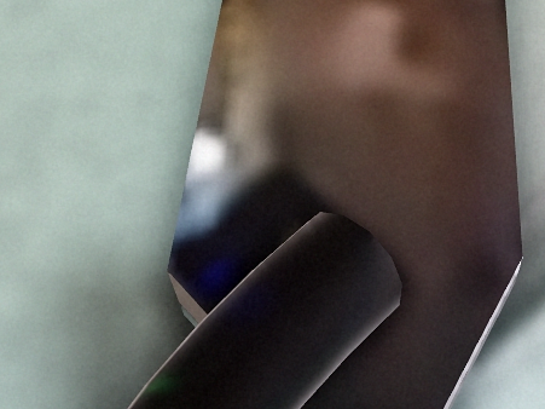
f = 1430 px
Which is farther out, pixel (354, 257) or pixel (525, 23)? Answer: Pixel (525, 23).
depth of pixel (386, 61) Answer: Approx. 14.5 centimetres.
What is the distance between the camera and pixel (155, 173)? Answer: Approx. 15.4 centimetres.
From where this photo was taken, how far away is pixel (151, 316)? Answer: Approx. 14.8 centimetres.
